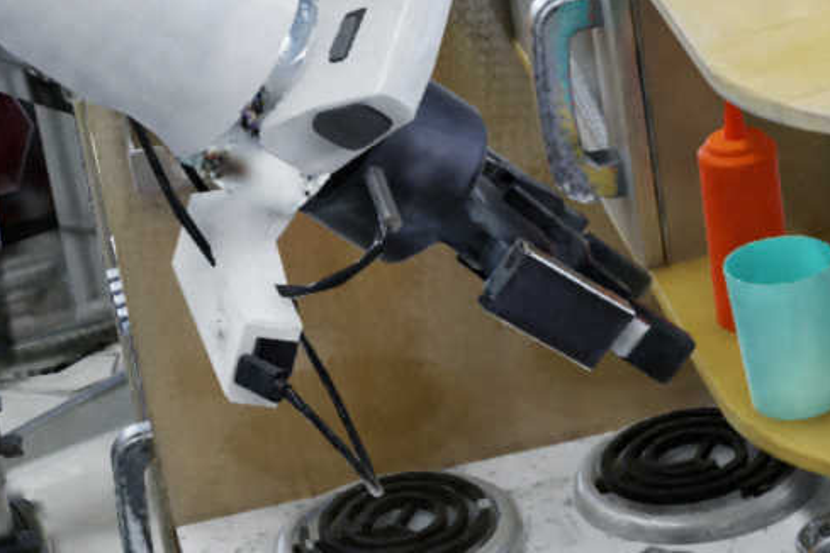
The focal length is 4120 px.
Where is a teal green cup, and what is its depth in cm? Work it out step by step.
Location: (783, 279)
Endpoints: (777, 237), (793, 420)
Size in pixels = sqrt((793 - 777)^2 + (420 - 237)^2) = 184 px
True size ≈ 7.9 cm
Depth = focal length * true size / size in pixels = 4120 * 7.9 / 184 = 176.9 cm
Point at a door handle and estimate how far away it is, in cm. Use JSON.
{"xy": [596, 41], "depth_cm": 190.0}
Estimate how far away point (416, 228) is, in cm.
164.9
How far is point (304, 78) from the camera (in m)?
1.61
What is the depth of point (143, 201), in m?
2.17
